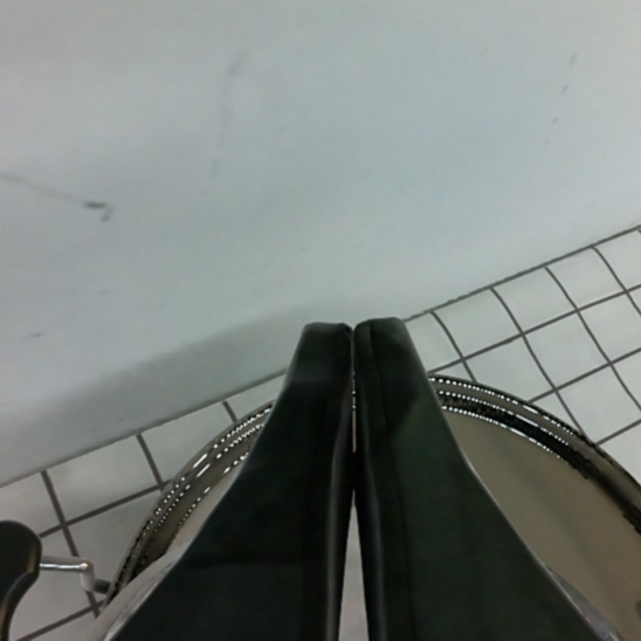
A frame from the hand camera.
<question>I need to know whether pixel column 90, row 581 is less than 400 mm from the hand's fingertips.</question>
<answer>Yes</answer>
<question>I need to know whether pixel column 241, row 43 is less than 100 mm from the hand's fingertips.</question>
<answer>No</answer>
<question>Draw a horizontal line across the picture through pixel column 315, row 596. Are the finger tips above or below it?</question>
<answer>Above</answer>
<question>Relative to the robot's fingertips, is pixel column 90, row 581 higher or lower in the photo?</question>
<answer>Lower</answer>
